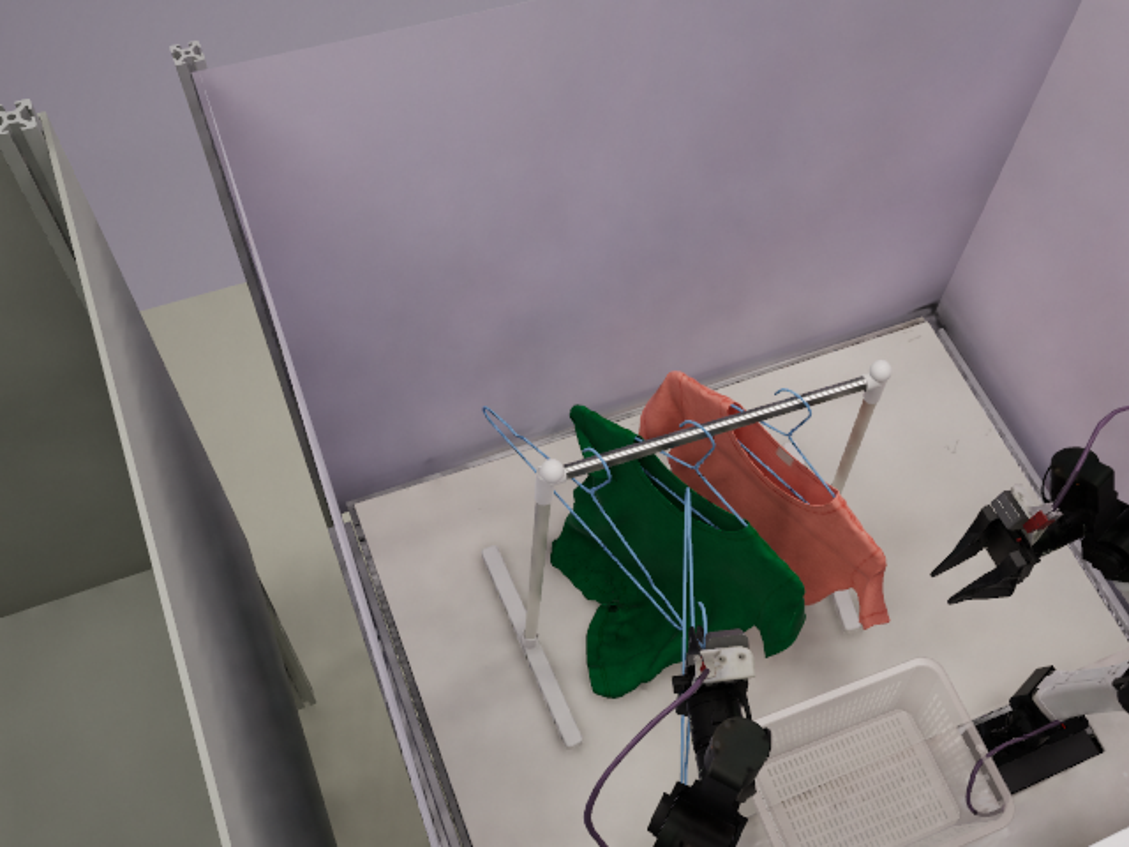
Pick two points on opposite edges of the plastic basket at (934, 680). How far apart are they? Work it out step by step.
True size ~ 35.6 cm
Edge pixels: (760, 820), (980, 735)
Size in the image = sqrt((980 - 760)**2 + (820 - 735)**2) = 236 px
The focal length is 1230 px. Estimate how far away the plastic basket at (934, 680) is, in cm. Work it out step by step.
Depth = focal length * true size / size in the image = 1230 * 35.6 / 236 = 185.5 cm
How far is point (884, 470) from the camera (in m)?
2.186
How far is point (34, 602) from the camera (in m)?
1.953
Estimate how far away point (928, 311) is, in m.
2.409
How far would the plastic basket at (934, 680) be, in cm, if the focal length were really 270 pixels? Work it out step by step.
Depth = focal length * true size / size in the image = 270 * 35.6 / 236 = 40.7 cm
